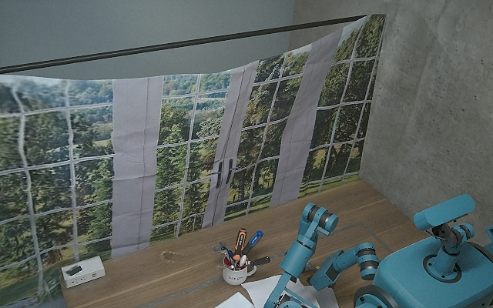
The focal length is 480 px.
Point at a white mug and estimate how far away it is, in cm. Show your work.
Position in the image: (233, 278)
Edges: (222, 275), (250, 275)
Apparent span = 250 - 222 = 28 px
Actual span ~ 10.8 cm
Depth = focal length * actual span / apparent span = 480 * 10.8 / 28 = 185.1 cm
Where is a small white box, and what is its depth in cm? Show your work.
Position in the image: (72, 272)
Edges: (80, 261), (86, 282)
Apparent span = sqrt((86 - 80)**2 + (282 - 261)**2) = 22 px
Actual span ~ 8.4 cm
Depth = focal length * actual span / apparent span = 480 * 8.4 / 22 = 183.3 cm
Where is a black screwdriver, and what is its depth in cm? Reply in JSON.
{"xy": [260, 260], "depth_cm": 169.7}
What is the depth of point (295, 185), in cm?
218.8
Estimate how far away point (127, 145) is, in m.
1.544
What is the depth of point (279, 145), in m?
1.994
